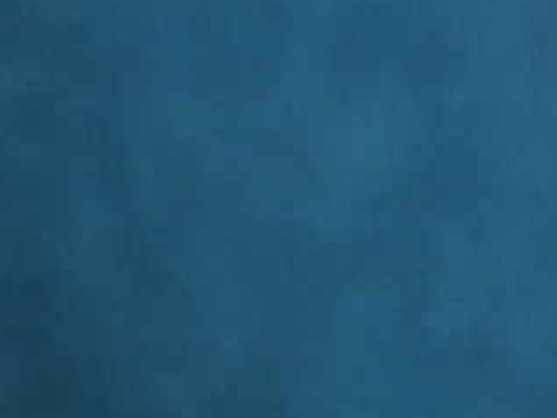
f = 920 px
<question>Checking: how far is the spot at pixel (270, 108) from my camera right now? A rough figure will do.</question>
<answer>18 cm</answer>
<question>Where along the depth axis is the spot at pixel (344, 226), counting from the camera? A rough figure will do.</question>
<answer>18 cm</answer>
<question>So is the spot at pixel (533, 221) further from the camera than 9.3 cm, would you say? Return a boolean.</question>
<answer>True</answer>
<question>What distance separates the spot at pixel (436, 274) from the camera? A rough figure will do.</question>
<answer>18 cm</answer>
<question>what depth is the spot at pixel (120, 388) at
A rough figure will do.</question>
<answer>17 cm</answer>
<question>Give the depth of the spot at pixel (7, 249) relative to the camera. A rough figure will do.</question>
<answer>17 cm</answer>
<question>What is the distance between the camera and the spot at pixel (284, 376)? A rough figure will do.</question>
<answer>18 cm</answer>
